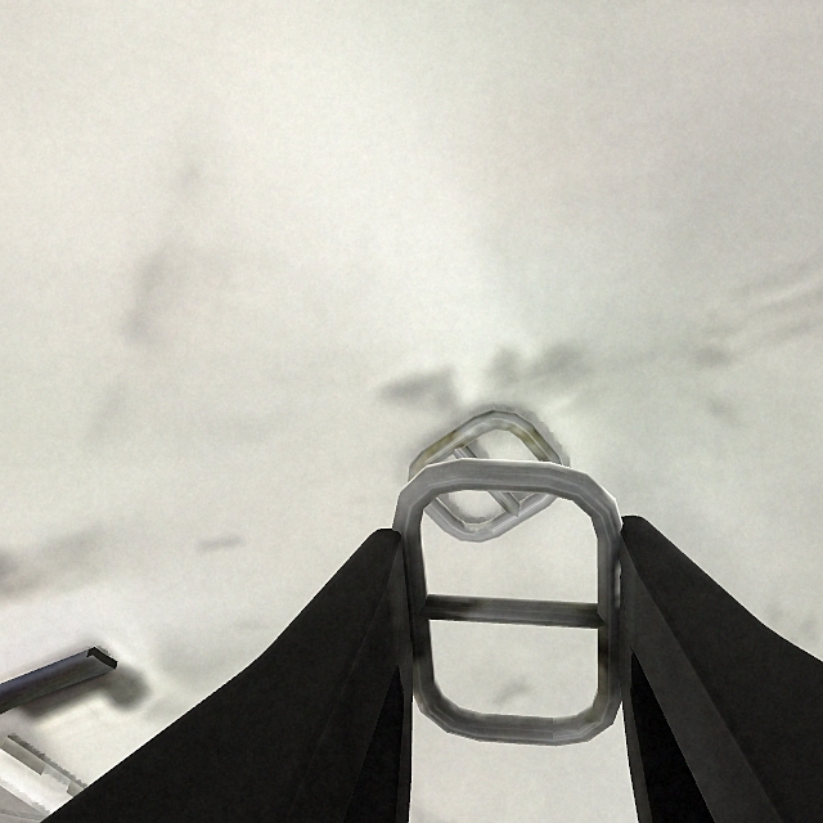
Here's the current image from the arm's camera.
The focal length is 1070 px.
<question>How far do the fingertips need to slide left or right to match up with the short white strip located at column 13, row 774?</question>
<answer>Left: 8.7cm.</answer>
<question>Along the direction of approach, how far does the short white strip located at column 13, row 774 lie ahead of the tips?</question>
<answer>4.1cm.</answer>
